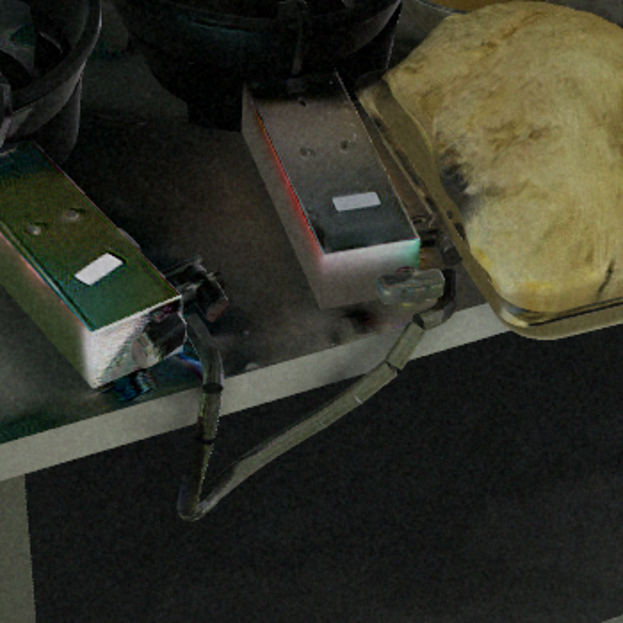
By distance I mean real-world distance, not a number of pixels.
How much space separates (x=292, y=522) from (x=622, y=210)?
2.759 feet

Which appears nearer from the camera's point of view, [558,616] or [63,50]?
[63,50]

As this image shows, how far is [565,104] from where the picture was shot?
2063 millimetres

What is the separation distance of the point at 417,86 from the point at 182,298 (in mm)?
311

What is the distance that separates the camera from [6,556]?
7.035ft

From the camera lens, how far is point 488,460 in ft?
9.341

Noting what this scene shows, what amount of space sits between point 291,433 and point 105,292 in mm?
205

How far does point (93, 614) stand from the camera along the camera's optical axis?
2659 millimetres

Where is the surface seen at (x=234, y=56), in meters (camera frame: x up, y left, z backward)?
(0.226, 0.069, -2.195)

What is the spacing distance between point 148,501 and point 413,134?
700mm

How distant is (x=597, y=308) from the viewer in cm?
202.3

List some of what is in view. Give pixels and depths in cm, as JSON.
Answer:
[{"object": "gas hose", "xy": [203, 342], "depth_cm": 201.5}]

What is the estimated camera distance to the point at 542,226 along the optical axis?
2022 mm

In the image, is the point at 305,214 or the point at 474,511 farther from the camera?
the point at 474,511

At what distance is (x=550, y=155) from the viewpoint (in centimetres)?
204.6

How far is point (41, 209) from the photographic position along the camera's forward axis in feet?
6.823

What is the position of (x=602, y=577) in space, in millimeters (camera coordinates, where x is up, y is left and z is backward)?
(-292, -319, -2714)

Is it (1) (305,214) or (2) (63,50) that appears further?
(2) (63,50)
